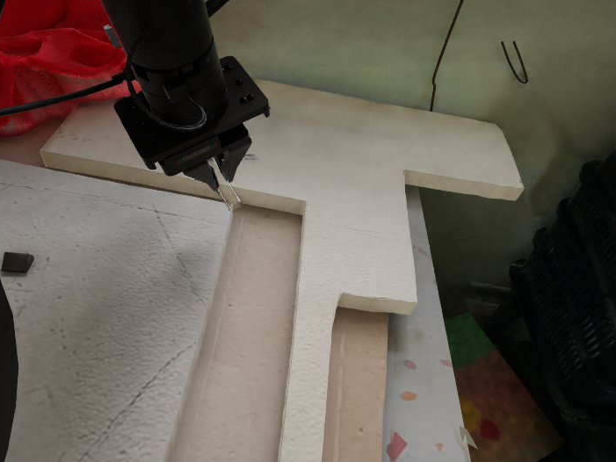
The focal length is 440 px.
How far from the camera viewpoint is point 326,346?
15.13 inches

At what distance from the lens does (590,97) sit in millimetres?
687

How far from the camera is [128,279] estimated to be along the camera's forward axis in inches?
15.72

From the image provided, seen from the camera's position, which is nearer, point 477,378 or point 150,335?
point 150,335

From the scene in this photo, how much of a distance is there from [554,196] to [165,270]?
75.5 centimetres

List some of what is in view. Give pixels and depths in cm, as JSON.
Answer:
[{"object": "large white foam slab", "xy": [317, 144], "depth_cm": 57.6}, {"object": "small dark block", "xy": [20, 259], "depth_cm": 38.7}]

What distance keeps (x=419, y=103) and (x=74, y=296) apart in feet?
1.850

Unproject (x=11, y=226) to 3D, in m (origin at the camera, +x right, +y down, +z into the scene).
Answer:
(-0.277, -0.005, 0.420)

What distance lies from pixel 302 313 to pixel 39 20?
52.4cm

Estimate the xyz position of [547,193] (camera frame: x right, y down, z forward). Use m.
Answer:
(0.462, -0.072, 0.839)

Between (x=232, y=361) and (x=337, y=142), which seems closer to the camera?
(x=232, y=361)

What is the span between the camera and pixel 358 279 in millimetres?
438

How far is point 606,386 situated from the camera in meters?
0.611

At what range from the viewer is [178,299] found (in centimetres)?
39.3

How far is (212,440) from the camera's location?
34.4 centimetres

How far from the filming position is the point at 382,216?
0.504 metres

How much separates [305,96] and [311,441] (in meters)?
0.479

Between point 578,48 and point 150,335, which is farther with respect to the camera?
point 578,48
